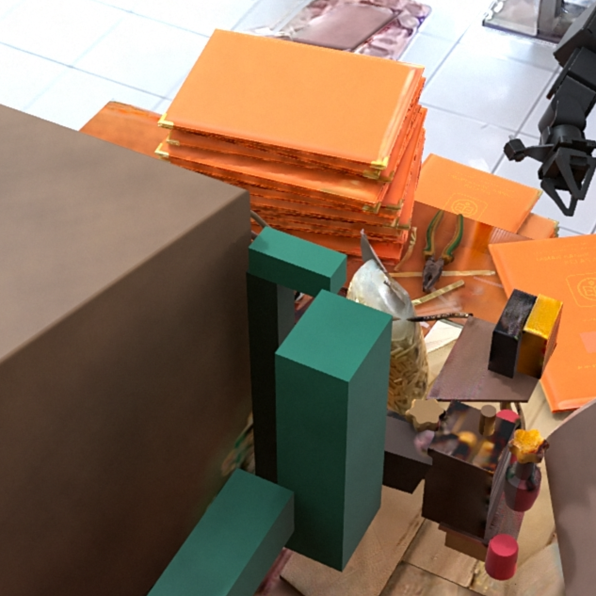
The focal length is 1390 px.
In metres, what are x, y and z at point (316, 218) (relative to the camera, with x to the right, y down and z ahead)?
(0.028, -0.119, 2.081)

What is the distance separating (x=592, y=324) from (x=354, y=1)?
2208mm

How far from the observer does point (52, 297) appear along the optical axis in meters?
1.34

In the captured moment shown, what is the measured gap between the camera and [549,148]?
2200 mm

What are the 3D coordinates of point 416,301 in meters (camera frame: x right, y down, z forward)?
(0.176, 0.006, 2.057)

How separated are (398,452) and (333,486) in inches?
5.46

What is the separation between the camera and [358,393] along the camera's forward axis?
4.498ft

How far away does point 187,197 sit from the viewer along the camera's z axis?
1439 mm

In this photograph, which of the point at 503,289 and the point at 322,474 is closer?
the point at 322,474

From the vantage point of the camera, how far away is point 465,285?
208.5cm

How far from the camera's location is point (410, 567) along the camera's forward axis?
1735 mm

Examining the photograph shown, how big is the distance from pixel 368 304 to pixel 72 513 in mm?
534

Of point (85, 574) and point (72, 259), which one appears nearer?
point (72, 259)

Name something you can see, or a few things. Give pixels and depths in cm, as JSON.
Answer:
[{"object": "orange folder", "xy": [281, 98], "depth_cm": 206.3}, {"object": "green handled pliers", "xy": [435, 273], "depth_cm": 208.4}]

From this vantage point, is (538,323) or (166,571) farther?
(538,323)

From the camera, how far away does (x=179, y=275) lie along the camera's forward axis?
142.8 cm

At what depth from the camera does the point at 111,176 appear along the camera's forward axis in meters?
1.46

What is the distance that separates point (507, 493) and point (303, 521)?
0.24m
